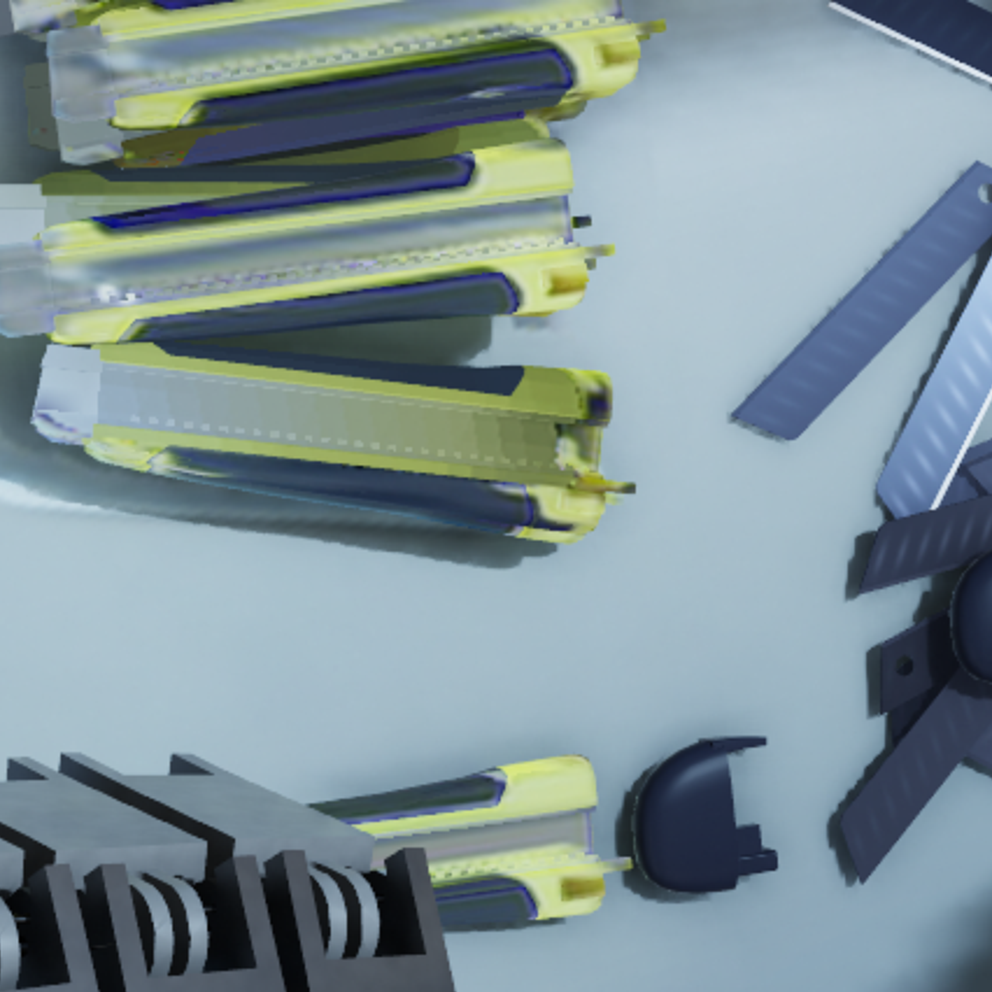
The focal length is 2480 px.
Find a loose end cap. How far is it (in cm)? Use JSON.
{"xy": [697, 853], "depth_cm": 60.8}
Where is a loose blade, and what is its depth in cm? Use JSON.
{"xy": [934, 415], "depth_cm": 63.6}
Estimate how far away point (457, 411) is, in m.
0.572
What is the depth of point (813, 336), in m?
0.627
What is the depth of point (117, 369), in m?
0.544
